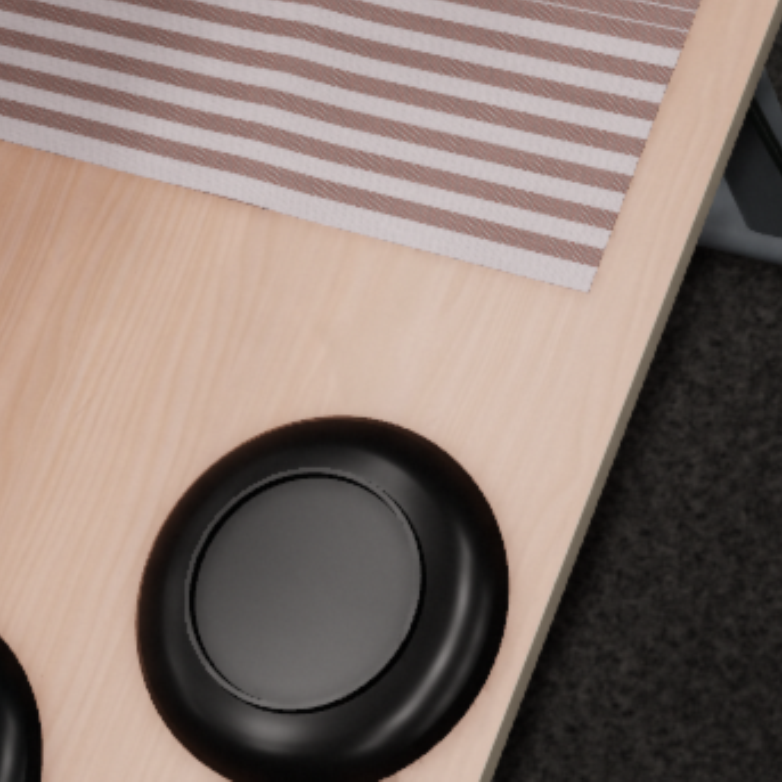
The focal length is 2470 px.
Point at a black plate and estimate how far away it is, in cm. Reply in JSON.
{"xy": [388, 557], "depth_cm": 129.0}
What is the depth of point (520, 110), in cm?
138.8
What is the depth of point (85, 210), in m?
1.47
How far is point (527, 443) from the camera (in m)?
1.31
